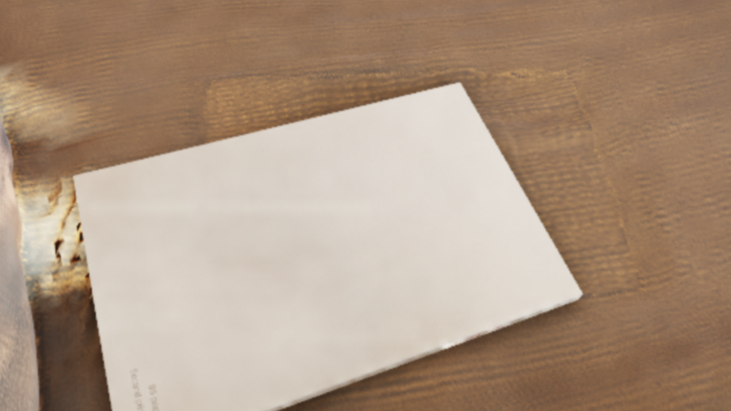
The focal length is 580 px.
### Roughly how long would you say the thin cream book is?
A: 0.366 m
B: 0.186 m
B

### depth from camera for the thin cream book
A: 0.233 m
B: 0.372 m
A

